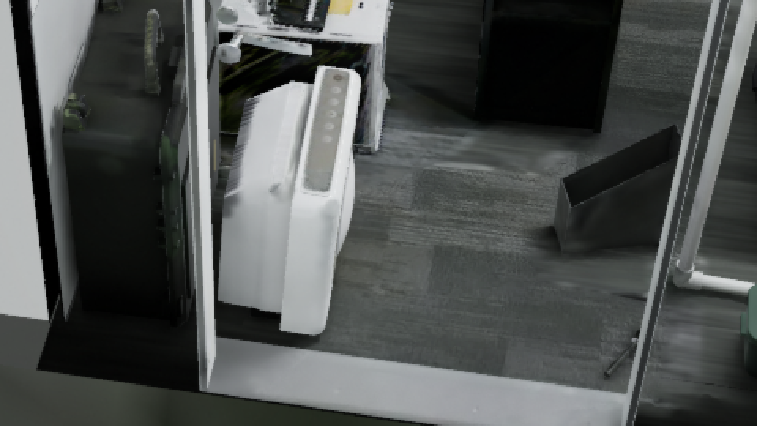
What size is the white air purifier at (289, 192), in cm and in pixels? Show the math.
True span ≈ 52.7 cm
Edges: (271, 318), (305, 83)
Apparent span = sqrt((305 - 271)^2 + (318 - 83)^2) = 237 px
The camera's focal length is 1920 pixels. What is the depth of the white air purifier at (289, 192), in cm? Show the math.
Distance from the camera = focal length * true span / apparent span = 1920 * 52.7 / 237 = 426.9 cm
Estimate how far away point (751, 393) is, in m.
4.148
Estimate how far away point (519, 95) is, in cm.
464.7
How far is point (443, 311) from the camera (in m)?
4.287
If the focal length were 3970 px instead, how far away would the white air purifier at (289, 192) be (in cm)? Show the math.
Distance from the camera = focal length * true span / apparent span = 3970 * 52.7 / 237 = 882.8 cm
